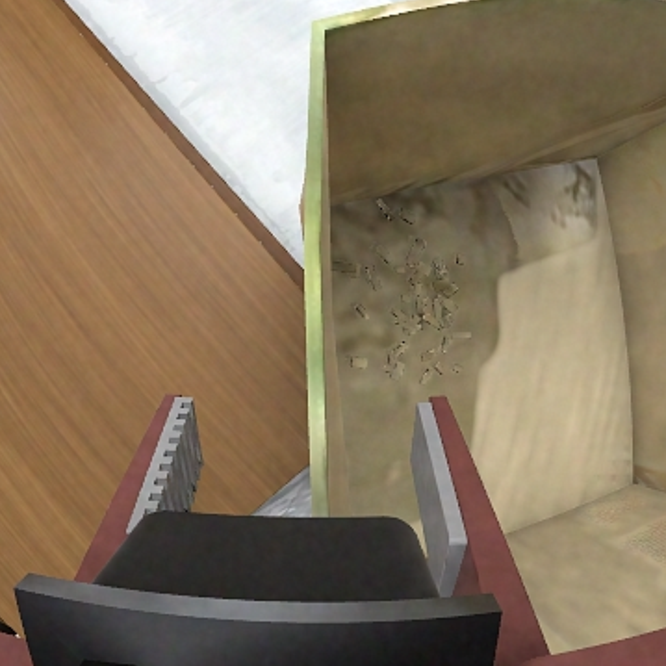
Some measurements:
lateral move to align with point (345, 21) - 0.010 m to the right
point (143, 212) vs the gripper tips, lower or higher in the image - higher
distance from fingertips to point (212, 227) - 0.235 m
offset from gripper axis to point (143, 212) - 0.109 m to the left, then 0.013 m down
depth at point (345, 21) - 0.132 m
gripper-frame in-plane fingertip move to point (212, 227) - 0.065 m to the left, then 0.024 m down
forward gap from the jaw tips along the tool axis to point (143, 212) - 0.224 m
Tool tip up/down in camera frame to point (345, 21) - up
